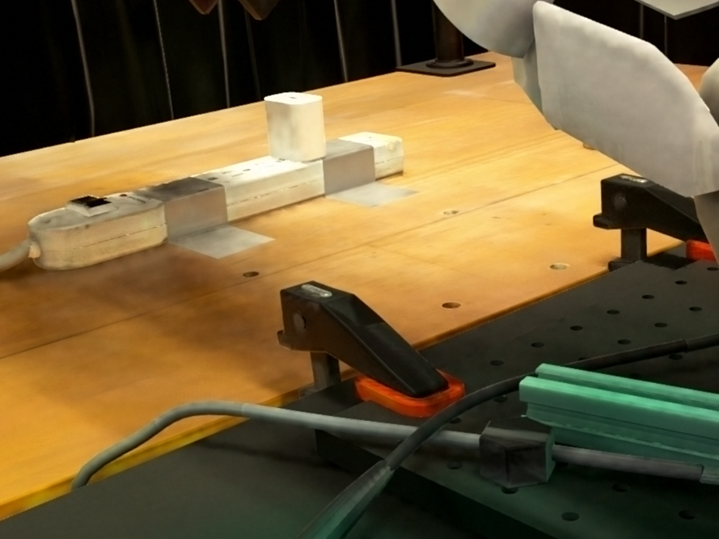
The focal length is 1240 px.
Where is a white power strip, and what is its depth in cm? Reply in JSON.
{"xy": [66, 231], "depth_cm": 74.6}
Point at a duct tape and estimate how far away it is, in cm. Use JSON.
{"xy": [339, 168], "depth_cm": 87.1}
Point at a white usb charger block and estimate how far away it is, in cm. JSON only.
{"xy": [302, 133], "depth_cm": 84.8}
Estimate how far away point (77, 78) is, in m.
1.131
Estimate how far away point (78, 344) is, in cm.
63.1
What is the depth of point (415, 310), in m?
0.638
